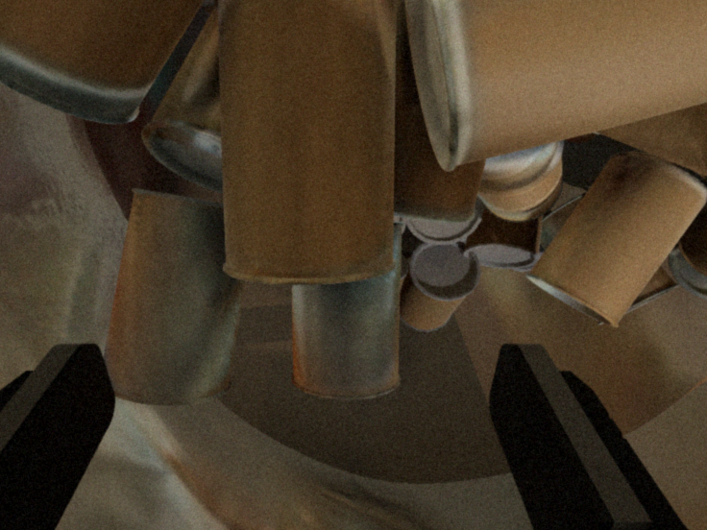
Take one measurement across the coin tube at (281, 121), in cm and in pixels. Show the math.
Real size ≈ 5.9 cm
Edges: (220, 121), (394, 121)
Size in the image = 394 - 220 = 174 px
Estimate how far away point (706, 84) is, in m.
0.117
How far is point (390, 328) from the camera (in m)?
0.246
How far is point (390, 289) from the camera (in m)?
0.243
